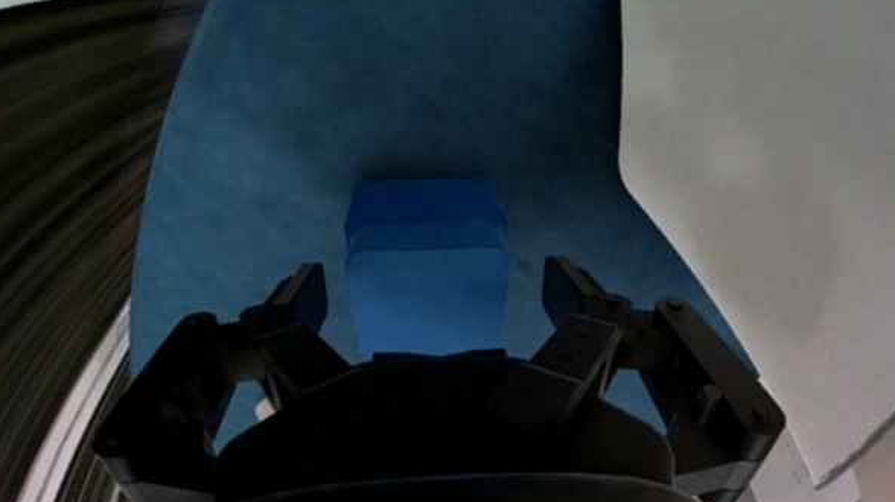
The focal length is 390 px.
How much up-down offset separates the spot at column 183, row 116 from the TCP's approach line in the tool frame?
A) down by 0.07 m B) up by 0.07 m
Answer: B
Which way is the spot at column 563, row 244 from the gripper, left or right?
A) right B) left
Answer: A
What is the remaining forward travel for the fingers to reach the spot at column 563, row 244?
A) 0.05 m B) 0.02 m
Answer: A
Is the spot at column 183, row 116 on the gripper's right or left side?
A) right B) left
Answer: B
